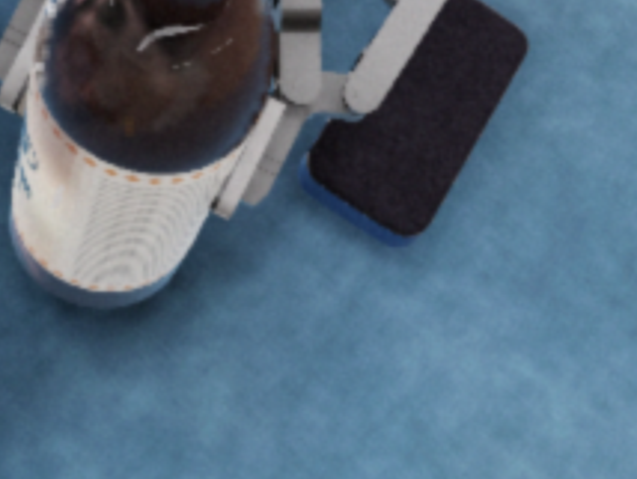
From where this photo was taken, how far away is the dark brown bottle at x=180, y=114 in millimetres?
That's 316 mm.
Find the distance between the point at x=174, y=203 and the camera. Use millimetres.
Approximately 362 mm.
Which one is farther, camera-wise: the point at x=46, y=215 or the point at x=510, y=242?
I'd go with the point at x=510, y=242.
